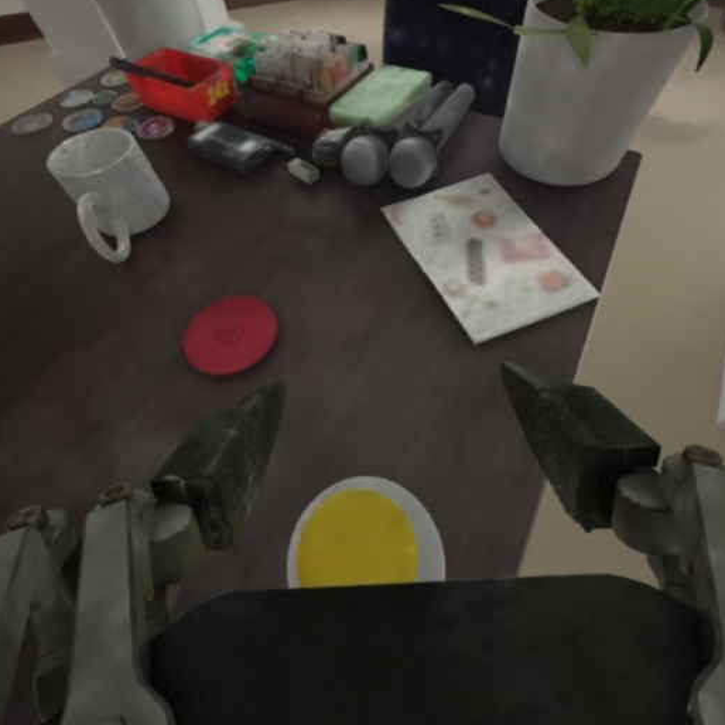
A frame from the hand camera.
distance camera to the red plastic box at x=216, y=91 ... 535 millimeters
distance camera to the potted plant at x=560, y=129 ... 381 millimeters
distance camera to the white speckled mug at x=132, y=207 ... 421 millimeters
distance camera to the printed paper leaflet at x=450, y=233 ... 410 millimeters
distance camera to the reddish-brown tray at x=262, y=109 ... 528 millimeters
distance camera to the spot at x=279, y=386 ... 131 millimeters
